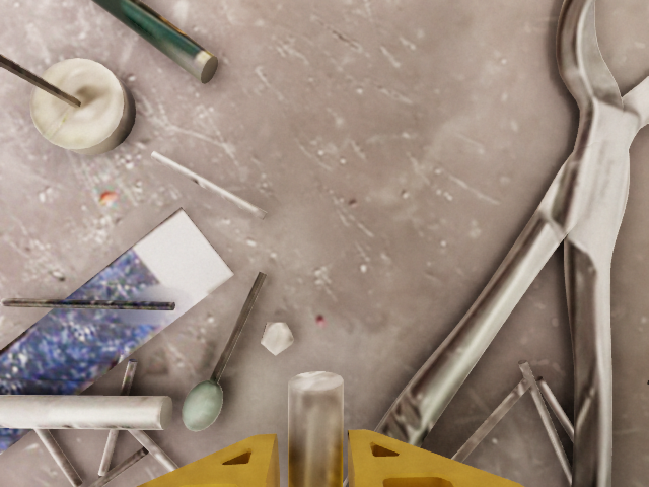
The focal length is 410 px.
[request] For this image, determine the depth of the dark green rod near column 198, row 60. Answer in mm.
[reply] Its depth is about 103 millimeters.
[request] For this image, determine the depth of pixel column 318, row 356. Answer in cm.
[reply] Approximately 11.3 centimeters.
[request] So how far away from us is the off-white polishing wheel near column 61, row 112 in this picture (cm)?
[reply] About 10.4 centimeters.
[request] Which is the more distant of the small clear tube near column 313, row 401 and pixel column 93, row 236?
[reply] Farther: pixel column 93, row 236
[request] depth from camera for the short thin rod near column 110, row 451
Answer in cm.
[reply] Its depth is about 11.1 centimeters.
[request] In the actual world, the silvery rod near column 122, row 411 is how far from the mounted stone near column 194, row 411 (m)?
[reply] My estimate is 0.018 meters.
